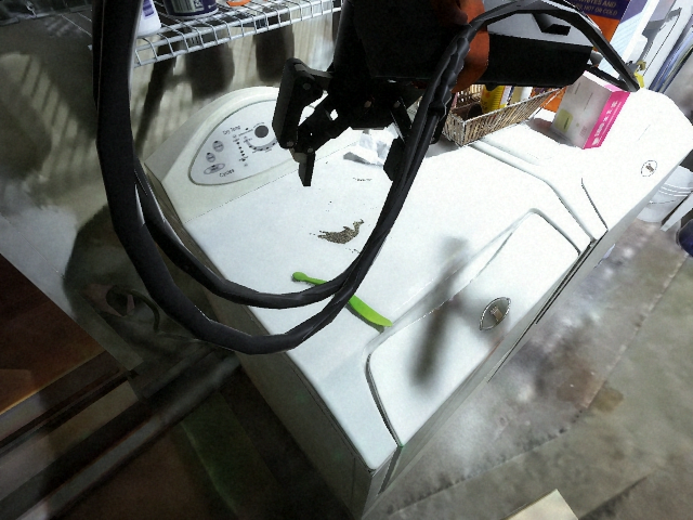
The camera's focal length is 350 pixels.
- farther of the white machine at x=412, y=360 and the wicker basket at x=507, y=121: wicker basket
- the white cloth at x=370, y=152 camera distance (centimeters): 85.9
- depth gap the point at x=573, y=384 vs the point at x=304, y=67 (centimeters): 116.4
- the point at x=128, y=398 depth from viewpoint (centimeters): 121.0
- the point at x=565, y=512 observed depth (centimeters): 50.6
- the point at x=596, y=307 vs the point at x=141, y=417 nearer: point at x=141, y=417
